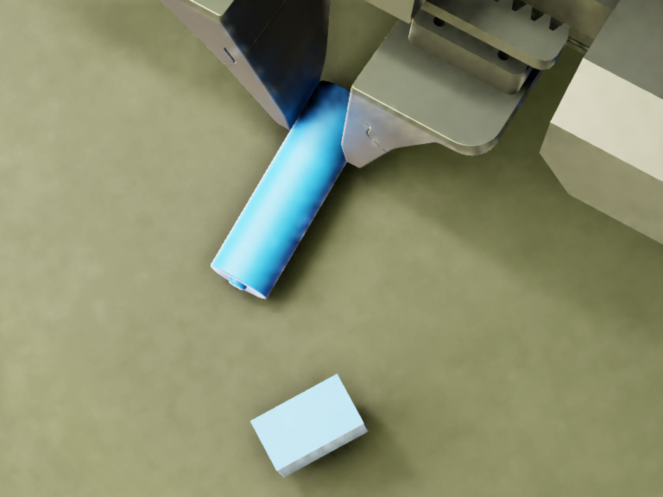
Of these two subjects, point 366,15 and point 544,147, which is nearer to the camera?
point 544,147

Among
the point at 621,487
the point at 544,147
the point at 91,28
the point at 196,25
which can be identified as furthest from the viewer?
the point at 91,28

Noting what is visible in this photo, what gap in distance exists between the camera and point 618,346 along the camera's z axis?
44.7 cm

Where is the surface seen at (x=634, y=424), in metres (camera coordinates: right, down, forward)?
(0.067, 0.039, 0.443)

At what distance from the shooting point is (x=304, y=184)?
44.4 cm

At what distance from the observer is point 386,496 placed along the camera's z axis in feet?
1.457

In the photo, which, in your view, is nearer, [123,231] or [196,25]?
[196,25]

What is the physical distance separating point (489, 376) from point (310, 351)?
0.041 meters

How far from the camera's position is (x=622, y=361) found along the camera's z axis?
1.463ft

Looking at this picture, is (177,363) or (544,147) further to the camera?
(177,363)

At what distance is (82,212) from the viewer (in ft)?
1.516

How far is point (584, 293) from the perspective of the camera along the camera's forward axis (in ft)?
1.475

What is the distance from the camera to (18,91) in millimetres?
469

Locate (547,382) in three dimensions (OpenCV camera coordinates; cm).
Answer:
(4.8, 3.0, 44.6)

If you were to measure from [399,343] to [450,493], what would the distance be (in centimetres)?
3.6

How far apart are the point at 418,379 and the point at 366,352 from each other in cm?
1.3

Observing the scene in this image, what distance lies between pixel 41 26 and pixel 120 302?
70 millimetres

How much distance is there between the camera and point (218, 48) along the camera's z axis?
0.411m

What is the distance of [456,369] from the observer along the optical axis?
0.448 m

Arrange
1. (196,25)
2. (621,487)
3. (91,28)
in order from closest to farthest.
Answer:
(196,25) < (621,487) < (91,28)

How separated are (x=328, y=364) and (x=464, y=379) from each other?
0.031 meters

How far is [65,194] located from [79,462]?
0.062 m

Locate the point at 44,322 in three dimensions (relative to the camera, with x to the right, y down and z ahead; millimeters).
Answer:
(-66, 17, 458)
